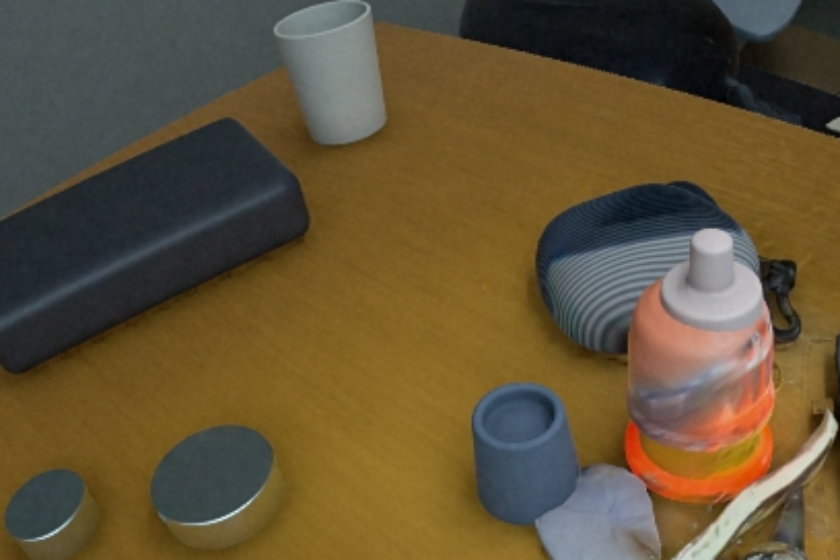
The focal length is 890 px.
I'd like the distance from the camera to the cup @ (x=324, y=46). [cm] 54.7 centimeters
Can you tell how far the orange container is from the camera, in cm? 29.0 centimeters
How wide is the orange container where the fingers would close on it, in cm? 5.1 centimeters
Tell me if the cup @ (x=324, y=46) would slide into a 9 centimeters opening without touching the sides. yes
